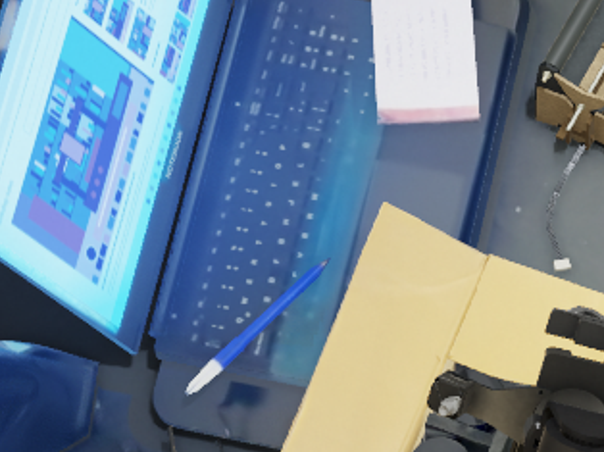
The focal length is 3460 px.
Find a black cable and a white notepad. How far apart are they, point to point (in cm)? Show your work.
Black cable: pixel (560, 264), depth ≈ 287.8 cm
White notepad: pixel (443, 68), depth ≈ 291.4 cm
Gap in the image plane ≈ 19.2 cm
Depth gap = 291.4 − 287.8 = 3.6 cm
Total distance = √(gap in the image plane² + depth gap²) = √(19.2² + 3.6²) = 19.5 cm
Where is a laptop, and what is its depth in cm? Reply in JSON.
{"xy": [127, 102], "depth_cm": 282.7}
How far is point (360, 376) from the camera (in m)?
2.67
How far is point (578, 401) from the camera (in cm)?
250.1
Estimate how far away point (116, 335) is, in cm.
279.4
